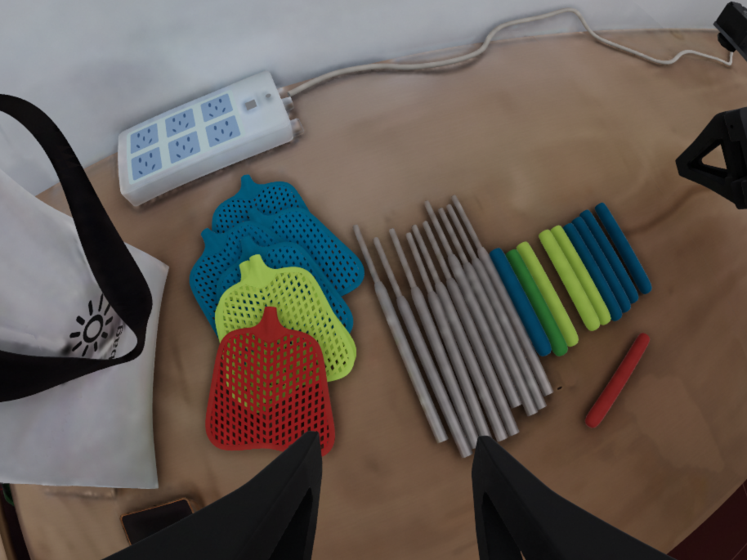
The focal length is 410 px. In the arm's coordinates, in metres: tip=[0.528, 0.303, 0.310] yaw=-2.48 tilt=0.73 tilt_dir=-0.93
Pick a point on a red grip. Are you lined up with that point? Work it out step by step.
Red grip: at (602, 404)
Spot straight below the gripper: (389, 439)
Offset right in the image ~ 0.177 m
Offset up in the image ~ 0.022 m
Image right, in the arm's axes = (cos(yaw), sin(yaw)) = (cos(-2.48), sin(-2.48)) = (-0.789, -0.614)
Image up, in the arm's axes = (-sin(yaw), cos(yaw)) = (0.614, -0.789)
Move = offset right * image right + offset up * image up = 0.177 * (-0.789, -0.614) + 0.022 * (0.614, -0.789) = (-0.126, -0.126) m
Goal = tip + move = (0.528, 0.303) + (-0.126, -0.126) = (0.402, 0.177) m
Distance to move = sqrt((-0.126)**2 + (-0.126)**2) = 0.178 m
Lined up (within 0.02 m)? 0.178 >= 0.02, so no
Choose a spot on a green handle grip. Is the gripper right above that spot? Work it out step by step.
Green handle grip: at (559, 347)
Spot straight below the gripper: (389, 439)
Offset right in the image ~ 0.139 m
Offset up in the image ~ 0.073 m
Image right, in the arm's axes = (cos(yaw), sin(yaw)) = (cos(-2.48), sin(-2.48)) = (-0.789, -0.614)
Image up, in the arm's axes = (-sin(yaw), cos(yaw)) = (0.614, -0.789)
Move = offset right * image right + offset up * image up = 0.139 * (-0.789, -0.614) + 0.073 * (0.614, -0.789) = (-0.065, -0.143) m
Goal = tip + move = (0.528, 0.303) + (-0.065, -0.143) = (0.463, 0.160) m
Distance to move = sqrt((-0.065)**2 + (-0.143)**2) = 0.157 m
Lined up (within 0.02 m)? 0.157 >= 0.02, so no
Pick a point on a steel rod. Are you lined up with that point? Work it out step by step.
Steel rod: at (510, 360)
Spot straight below the gripper: (389, 439)
Offset right in the image ~ 0.096 m
Offset up in the image ~ 0.063 m
Image right, in the arm's axes = (cos(yaw), sin(yaw)) = (cos(-2.48), sin(-2.48)) = (-0.789, -0.614)
Image up, in the arm's axes = (-sin(yaw), cos(yaw)) = (0.614, -0.789)
Move = offset right * image right + offset up * image up = 0.096 * (-0.789, -0.614) + 0.063 * (0.614, -0.789) = (-0.037, -0.109) m
Goal = tip + move = (0.528, 0.303) + (-0.037, -0.109) = (0.491, 0.194) m
Distance to move = sqrt((-0.037)**2 + (-0.109)**2) = 0.115 m
Lined up (within 0.02 m)? 0.115 >= 0.02, so no
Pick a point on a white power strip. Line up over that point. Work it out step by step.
White power strip: at (174, 157)
Spot straight below the gripper: (389, 439)
Offset right in the image ~ -0.226 m
Offset up in the image ~ 0.246 m
Image right, in the arm's axes = (cos(yaw), sin(yaw)) = (cos(-2.48), sin(-2.48)) = (-0.789, -0.614)
Image up, in the arm's axes = (-sin(yaw), cos(yaw)) = (0.614, -0.789)
Move = offset right * image right + offset up * image up = -0.226 * (-0.789, -0.614) + 0.246 * (0.614, -0.789) = (0.329, -0.055) m
Goal = tip + move = (0.528, 0.303) + (0.329, -0.055) = (0.857, 0.248) m
Distance to move = sqrt(0.329**2 + (-0.055)**2) = 0.334 m
Lined up before the move (within 0.02 m)? 0.334 >= 0.02, so no
